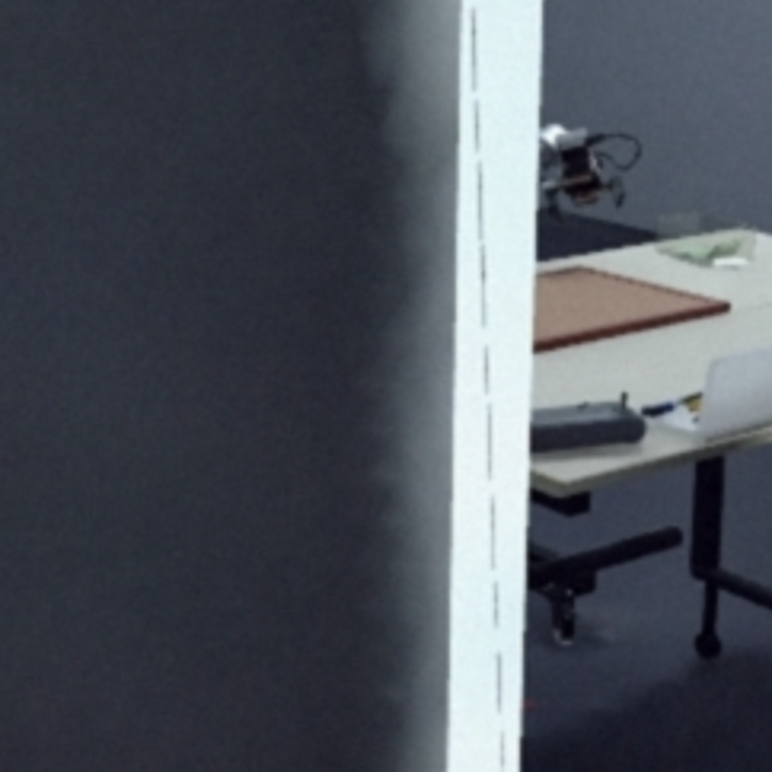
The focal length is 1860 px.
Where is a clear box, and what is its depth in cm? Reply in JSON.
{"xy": [712, 247], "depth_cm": 293.5}
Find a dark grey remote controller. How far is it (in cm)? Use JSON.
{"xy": [610, 419], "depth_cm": 205.9}
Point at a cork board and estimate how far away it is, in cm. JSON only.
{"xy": [639, 307], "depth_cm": 264.4}
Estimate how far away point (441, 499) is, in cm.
185.0
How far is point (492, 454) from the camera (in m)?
1.866
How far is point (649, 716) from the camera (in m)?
3.144
